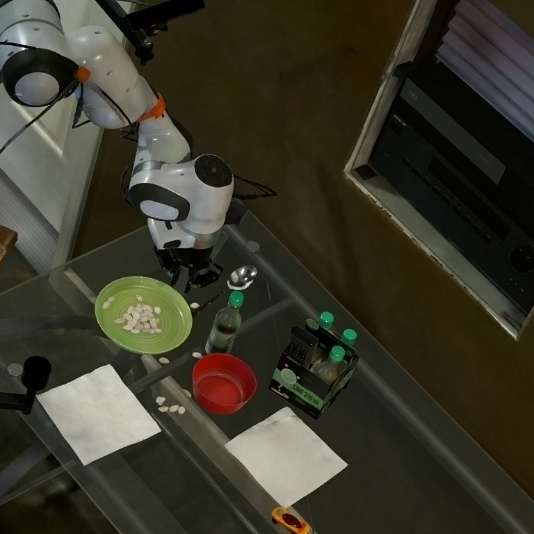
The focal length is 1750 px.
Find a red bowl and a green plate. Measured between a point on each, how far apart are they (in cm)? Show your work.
Red bowl: at (220, 378), depth ≈ 326.7 cm
Green plate: at (140, 343), depth ≈ 327.3 cm
Gap in the image plane ≈ 16.5 cm
Depth gap = 327.3 − 326.7 = 0.6 cm
Distance = √(gap in the image plane² + depth gap²) = √(16.5² + 0.6²) = 16.5 cm
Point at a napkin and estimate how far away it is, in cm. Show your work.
Position in the image: (279, 462)
Edges: (256, 424), (316, 488)
Size in pixels = √((316 − 256)² + (488 − 424)²) = 88 px
Physical size ≈ 16.5 cm
Distance from the camera = focal length × physical size / size in pixels = 1750 × 16.5 / 88 = 328.1 cm
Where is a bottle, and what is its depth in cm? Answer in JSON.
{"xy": [218, 337], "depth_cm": 325.1}
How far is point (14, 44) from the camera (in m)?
2.683
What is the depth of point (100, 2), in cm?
328.6
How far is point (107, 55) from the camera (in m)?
2.784
